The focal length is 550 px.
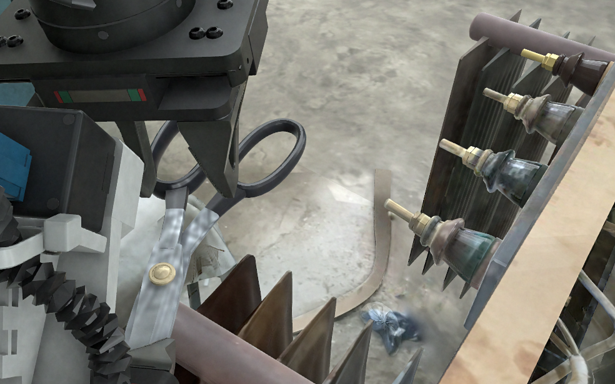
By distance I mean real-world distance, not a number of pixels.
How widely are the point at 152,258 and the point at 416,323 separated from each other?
1.29 meters

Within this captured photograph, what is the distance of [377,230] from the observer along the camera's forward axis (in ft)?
5.57

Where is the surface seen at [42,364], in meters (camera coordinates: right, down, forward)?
(-0.071, 0.046, 0.146)

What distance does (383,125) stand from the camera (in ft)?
6.85

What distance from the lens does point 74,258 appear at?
15.5 cm

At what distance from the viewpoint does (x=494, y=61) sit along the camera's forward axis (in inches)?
36.57

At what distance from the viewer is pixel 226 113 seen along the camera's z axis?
19.9 centimetres

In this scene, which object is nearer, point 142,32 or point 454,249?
point 142,32

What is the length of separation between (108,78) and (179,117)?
0.03 meters

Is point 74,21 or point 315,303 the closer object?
point 74,21

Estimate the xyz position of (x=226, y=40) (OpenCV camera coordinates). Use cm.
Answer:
(-2.7, -5.1, 18.5)

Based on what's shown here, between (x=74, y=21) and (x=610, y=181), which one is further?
(x=610, y=181)

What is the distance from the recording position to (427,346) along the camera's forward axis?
4.697 ft

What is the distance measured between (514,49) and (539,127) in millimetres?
358

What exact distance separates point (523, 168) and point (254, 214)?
125.7cm

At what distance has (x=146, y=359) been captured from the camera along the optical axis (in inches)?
7.03

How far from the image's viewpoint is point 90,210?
148 millimetres
